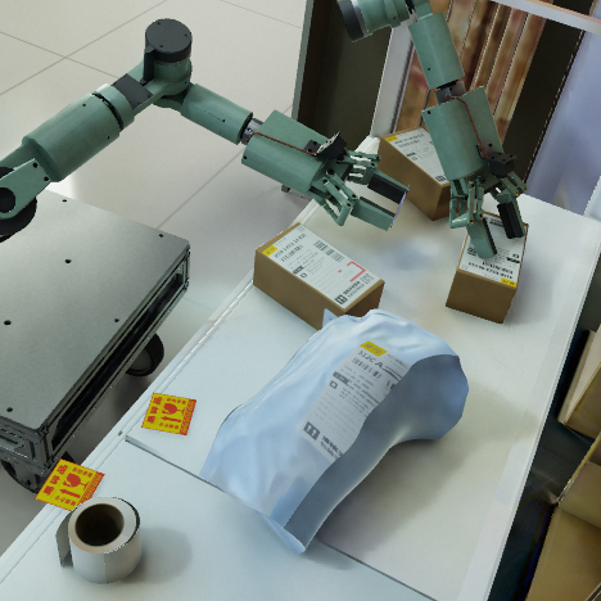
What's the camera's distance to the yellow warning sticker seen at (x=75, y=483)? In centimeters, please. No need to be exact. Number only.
77
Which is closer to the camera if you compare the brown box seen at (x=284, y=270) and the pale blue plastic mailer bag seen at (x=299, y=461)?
pale blue plastic mailer bag
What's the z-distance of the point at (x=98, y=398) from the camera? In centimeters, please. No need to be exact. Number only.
144
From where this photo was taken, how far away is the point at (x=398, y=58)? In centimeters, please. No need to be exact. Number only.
119
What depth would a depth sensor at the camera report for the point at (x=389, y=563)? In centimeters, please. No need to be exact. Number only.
76
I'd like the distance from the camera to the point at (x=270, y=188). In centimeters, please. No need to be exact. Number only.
240
